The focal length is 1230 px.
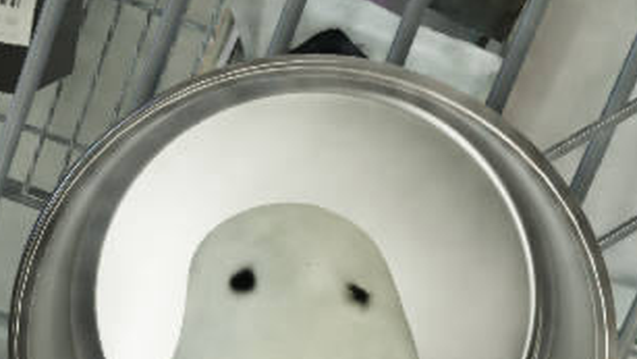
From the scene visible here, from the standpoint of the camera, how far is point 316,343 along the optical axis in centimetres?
13.5

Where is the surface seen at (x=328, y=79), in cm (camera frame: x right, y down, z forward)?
(0.2, -1.8, 21.8)

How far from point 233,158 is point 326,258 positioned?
0.086m

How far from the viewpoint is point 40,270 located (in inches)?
7.93

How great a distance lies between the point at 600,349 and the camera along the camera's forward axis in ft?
0.658

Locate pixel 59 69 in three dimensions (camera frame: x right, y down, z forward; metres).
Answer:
(-0.161, -0.068, 0.767)

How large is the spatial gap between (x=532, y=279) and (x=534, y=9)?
4.9 cm

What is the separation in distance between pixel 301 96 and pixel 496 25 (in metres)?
0.383

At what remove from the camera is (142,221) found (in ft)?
0.736

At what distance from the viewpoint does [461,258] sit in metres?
0.226

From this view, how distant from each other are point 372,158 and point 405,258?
20 mm

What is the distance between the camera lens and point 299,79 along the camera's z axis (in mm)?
218

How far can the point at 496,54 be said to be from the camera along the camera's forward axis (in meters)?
0.588

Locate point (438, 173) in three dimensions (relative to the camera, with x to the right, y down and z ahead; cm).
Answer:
(2.2, -0.1, 22.2)

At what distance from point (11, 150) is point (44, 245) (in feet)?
0.112

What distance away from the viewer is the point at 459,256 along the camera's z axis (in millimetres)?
226

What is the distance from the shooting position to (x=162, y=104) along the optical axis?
19.1cm
